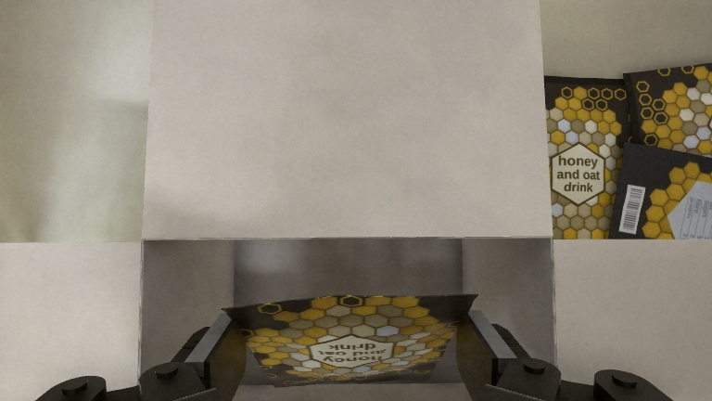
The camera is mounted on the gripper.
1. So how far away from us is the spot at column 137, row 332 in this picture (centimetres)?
13.6
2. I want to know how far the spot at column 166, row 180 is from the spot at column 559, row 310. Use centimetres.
13.3
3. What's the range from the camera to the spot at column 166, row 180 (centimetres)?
13.9
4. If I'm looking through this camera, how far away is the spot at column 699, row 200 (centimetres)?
24.4
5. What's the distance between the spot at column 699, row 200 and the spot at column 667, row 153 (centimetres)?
3.2
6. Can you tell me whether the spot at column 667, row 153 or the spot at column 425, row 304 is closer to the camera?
spot at column 425, row 304
